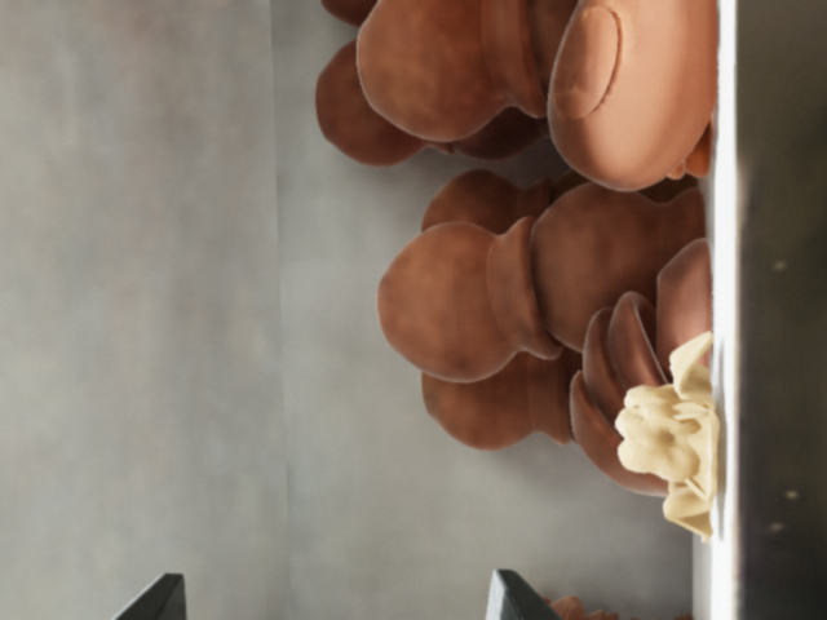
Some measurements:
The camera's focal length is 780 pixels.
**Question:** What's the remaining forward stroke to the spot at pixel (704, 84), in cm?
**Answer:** 17.9 cm

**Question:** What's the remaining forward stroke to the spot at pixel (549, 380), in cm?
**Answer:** 31.3 cm

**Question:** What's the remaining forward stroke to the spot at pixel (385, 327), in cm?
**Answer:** 28.9 cm

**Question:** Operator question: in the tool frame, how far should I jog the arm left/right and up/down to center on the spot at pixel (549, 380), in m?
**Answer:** right by 0.113 m, down by 0.134 m

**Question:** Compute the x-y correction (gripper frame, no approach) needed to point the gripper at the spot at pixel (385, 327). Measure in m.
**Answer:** right by 0.016 m, down by 0.089 m

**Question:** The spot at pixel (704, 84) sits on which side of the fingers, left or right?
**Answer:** right

